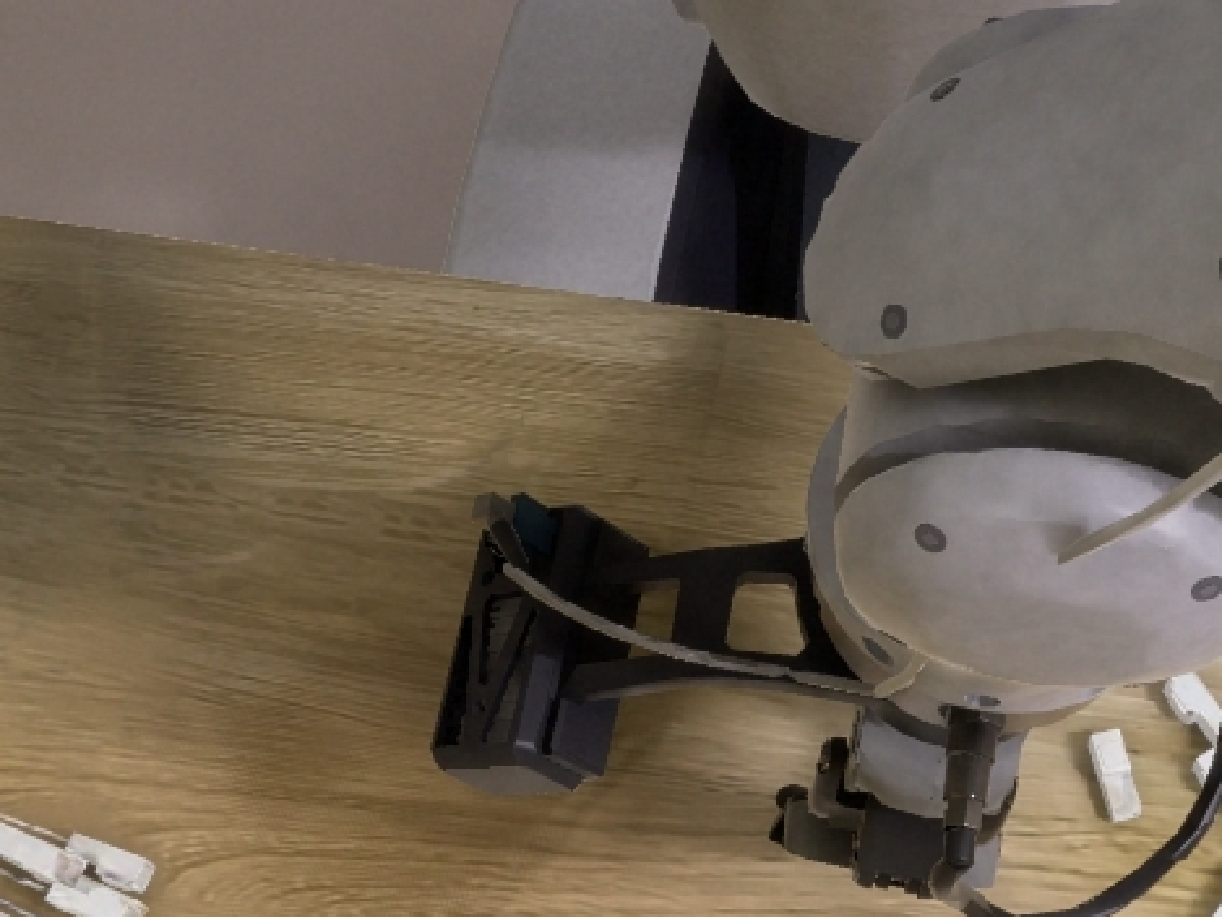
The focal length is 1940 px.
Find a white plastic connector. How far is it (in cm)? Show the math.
Pixel: (1111, 785)
Opposite edges: (1101, 732), (1127, 817)
Apparent size = sqrt((1127 - 1101)^2 + (817 - 732)^2) = 89 px
Actual size ≈ 2.7 cm
Depth = focal length * actual size / apparent size = 1940 * 2.7 / 89 = 58.9 cm
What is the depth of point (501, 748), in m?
0.449
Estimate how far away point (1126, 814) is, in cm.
58.1
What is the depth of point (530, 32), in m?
1.222
